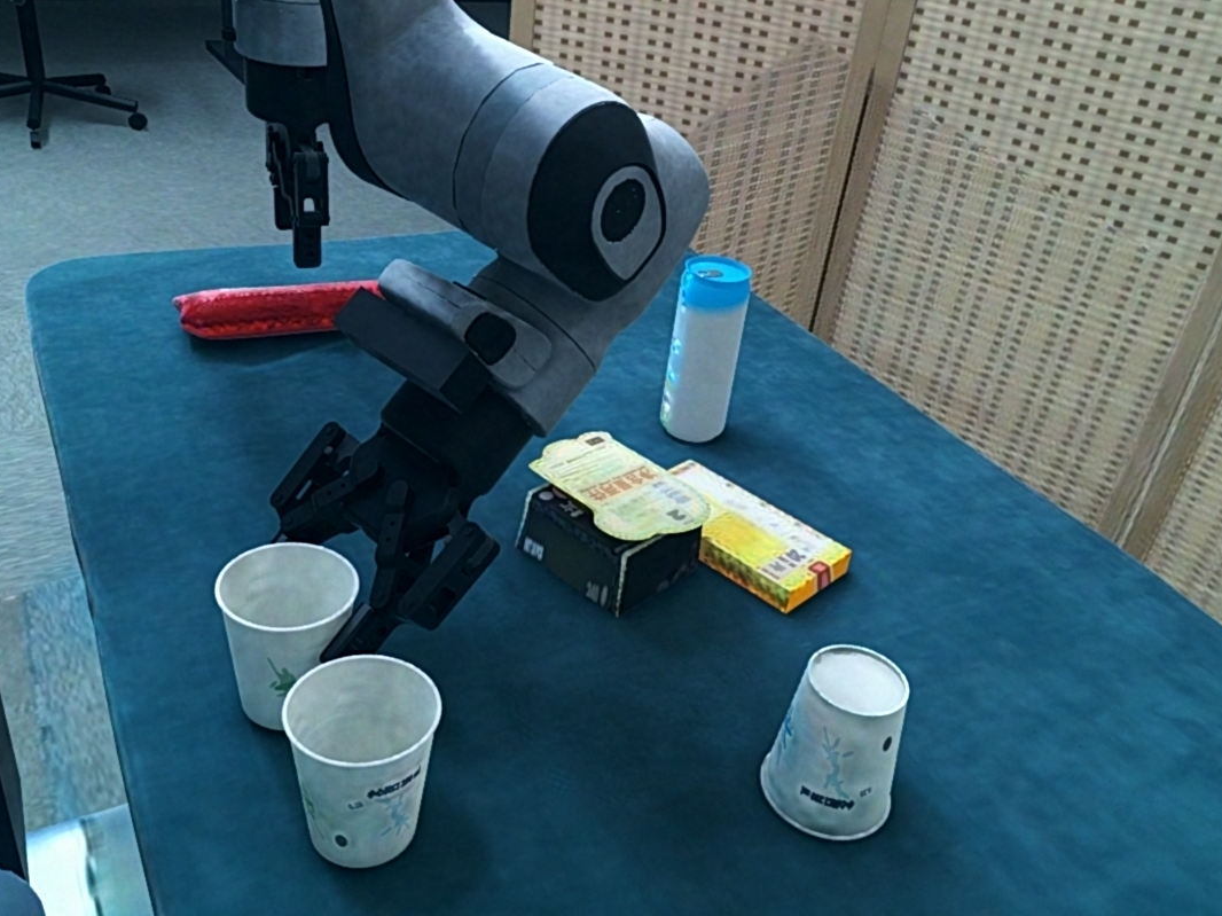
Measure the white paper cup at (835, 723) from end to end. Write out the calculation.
Physical span: about 10.1 cm
Opposite edges: (818, 836), (848, 645)
Apparent span = sqrt((848 - 818)^2 + (836 - 645)^2) = 193 px
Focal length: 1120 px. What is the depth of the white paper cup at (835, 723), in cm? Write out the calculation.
Depth = focal length * physical span / apparent span = 1120 * 10.1 / 193 = 58.6 cm
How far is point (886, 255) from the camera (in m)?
1.504
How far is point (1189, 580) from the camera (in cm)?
136.1
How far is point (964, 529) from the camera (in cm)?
86.1
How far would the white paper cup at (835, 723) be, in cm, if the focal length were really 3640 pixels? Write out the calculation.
Depth = focal length * physical span / apparent span = 3640 * 10.1 / 193 = 190.5 cm
